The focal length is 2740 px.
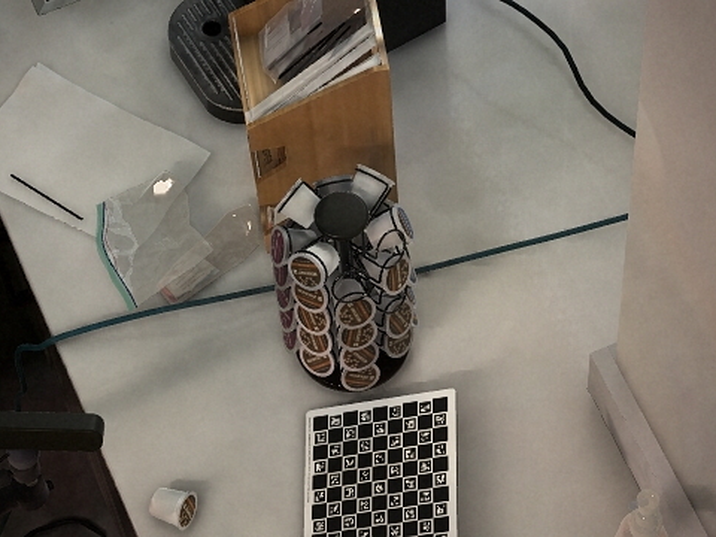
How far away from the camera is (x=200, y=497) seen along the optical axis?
340.9 cm

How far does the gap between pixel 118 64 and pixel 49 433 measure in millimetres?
914

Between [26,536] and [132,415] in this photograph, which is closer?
[132,415]

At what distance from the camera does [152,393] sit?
3478mm

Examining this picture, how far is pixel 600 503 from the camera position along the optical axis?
3381 millimetres

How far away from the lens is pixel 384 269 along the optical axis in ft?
10.517

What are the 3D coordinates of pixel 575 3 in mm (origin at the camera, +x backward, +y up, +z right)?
(-3722, 360, 295)

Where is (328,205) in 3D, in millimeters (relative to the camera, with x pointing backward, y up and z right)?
(-3207, 74, -34)

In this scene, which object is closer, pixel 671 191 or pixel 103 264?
pixel 671 191

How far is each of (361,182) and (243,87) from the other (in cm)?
23.0

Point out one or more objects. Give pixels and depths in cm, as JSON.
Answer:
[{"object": "white rectangular sheet", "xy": [112, 152], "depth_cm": 364.3}, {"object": "coffee pod carousel", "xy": [330, 214], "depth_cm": 320.2}, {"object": "paper-wrapped utensils", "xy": [319, 84], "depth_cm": 328.6}, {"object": "clear plastic bag", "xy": [129, 240], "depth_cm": 355.8}]

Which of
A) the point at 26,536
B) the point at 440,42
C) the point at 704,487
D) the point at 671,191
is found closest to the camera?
the point at 671,191

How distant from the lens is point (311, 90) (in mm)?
3293

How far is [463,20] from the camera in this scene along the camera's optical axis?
12.196 feet

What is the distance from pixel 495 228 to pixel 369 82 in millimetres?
409

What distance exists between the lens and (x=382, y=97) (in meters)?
3.267

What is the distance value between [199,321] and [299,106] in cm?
39.7

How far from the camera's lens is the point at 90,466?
4.386 metres
